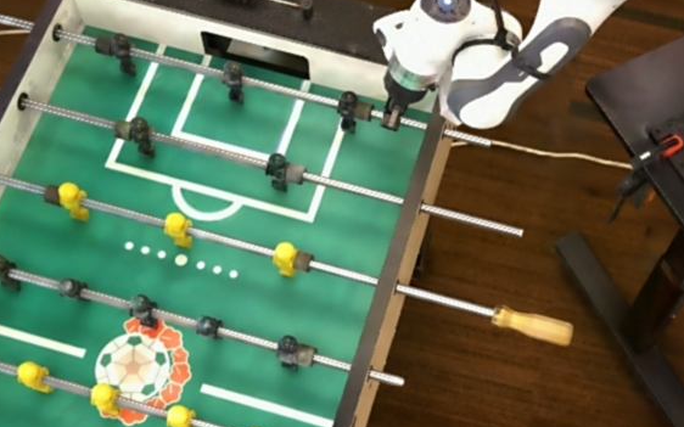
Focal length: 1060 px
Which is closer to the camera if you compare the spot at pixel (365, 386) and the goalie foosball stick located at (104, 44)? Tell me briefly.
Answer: Closer: the spot at pixel (365, 386)
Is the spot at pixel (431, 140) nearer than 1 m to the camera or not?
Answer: No.
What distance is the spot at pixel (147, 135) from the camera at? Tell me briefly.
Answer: About 1.80 m.
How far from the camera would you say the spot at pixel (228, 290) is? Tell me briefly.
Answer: 1.77 m from the camera.
